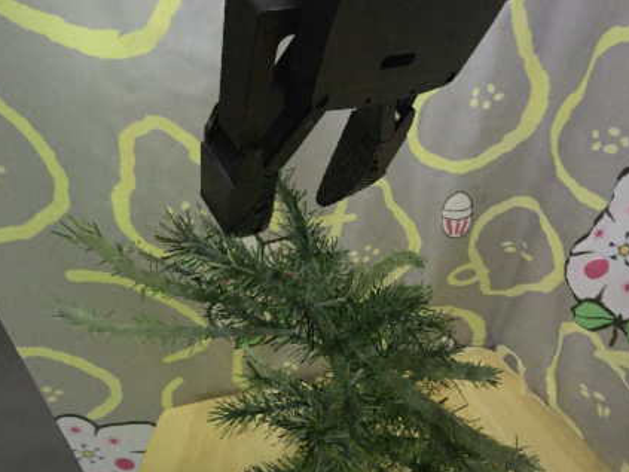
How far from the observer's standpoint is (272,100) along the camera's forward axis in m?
0.128

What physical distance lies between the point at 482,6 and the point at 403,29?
0.037m

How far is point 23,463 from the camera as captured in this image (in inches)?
54.45

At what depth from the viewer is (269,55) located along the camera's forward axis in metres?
0.110

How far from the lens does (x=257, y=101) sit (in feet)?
0.403

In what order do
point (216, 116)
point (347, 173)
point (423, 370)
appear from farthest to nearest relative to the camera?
point (347, 173) > point (423, 370) > point (216, 116)

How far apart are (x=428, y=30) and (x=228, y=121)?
78 mm

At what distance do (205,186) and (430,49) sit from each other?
4.54 inches

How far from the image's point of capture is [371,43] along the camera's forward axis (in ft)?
0.336

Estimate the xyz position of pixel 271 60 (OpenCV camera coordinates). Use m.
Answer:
(-0.012, -0.054, 0.112)

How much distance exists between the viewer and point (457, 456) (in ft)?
0.591

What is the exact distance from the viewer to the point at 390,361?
0.203m

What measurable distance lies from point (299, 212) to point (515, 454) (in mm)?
174

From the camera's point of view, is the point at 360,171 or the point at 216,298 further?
the point at 360,171

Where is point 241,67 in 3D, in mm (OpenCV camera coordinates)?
(-22, -53, 116)

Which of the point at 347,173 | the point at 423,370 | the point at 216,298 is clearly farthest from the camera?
the point at 347,173

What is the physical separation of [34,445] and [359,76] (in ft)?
6.566

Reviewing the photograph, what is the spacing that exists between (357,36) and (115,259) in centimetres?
12.1

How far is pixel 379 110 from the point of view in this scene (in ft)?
0.543

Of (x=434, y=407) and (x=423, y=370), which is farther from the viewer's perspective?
(x=423, y=370)

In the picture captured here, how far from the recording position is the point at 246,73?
11.5cm

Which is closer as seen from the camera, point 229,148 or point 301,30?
point 301,30

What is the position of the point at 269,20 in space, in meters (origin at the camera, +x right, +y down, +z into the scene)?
(-0.011, -0.059, 0.101)
